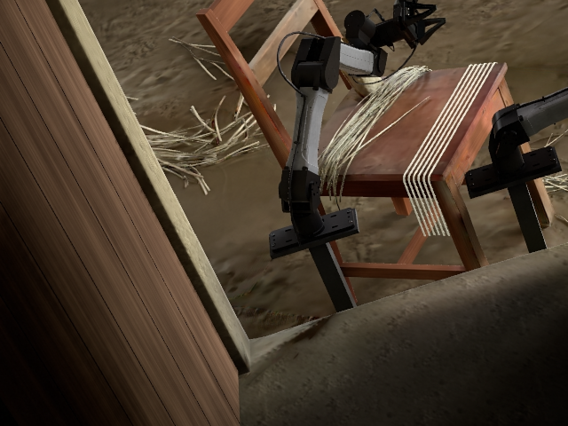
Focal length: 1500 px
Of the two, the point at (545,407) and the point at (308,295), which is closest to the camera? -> Looks like the point at (545,407).
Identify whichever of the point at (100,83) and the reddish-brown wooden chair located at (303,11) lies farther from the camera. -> The reddish-brown wooden chair located at (303,11) is the farther one.
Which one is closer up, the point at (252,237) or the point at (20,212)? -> The closer one is the point at (20,212).
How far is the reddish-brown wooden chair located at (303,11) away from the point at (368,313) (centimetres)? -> My estimate is 82 centimeters.
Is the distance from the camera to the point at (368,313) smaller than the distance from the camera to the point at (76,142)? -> no
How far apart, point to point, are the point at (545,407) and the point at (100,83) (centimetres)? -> Just about 107 centimeters.
